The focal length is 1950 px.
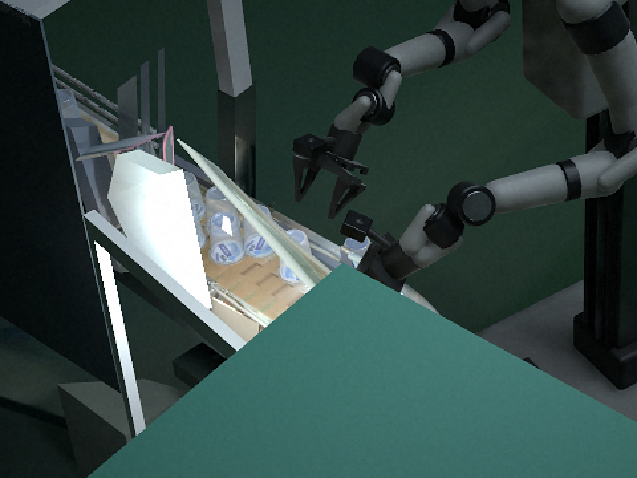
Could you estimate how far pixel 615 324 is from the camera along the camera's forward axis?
371.6 cm

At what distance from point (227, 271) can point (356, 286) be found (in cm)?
87.1

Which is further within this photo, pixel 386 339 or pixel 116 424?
pixel 116 424

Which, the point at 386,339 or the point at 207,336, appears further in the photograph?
the point at 207,336

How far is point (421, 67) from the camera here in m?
3.256

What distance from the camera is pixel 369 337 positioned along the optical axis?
2.385 meters

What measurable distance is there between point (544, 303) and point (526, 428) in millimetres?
1747

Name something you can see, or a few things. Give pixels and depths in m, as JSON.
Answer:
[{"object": "long rectangular panel", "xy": [308, 278], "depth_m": 2.776}, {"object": "pink edged plate", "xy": [167, 152], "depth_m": 3.154}]

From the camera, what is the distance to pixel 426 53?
3258 mm

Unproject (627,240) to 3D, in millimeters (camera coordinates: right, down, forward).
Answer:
(565, 4, 3570)

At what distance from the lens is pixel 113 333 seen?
315.2 centimetres

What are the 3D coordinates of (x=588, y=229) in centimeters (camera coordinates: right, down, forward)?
(50.2, -1.8, 362.2)

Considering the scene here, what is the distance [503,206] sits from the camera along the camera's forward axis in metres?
3.013

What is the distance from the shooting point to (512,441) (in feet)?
7.358

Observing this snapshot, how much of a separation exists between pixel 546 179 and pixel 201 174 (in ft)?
2.357

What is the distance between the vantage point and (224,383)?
2.348 meters

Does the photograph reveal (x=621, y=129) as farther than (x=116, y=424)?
No

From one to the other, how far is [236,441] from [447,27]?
1.247 metres
